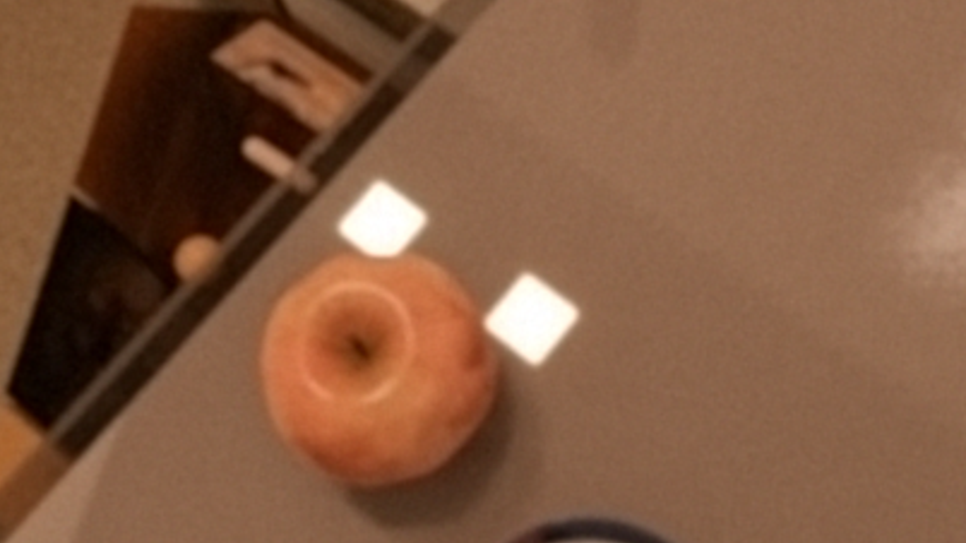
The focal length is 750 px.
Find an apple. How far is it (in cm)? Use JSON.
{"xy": [412, 339], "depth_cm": 23.2}
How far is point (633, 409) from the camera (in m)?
0.284
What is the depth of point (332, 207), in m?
0.327
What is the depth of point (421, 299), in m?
0.237
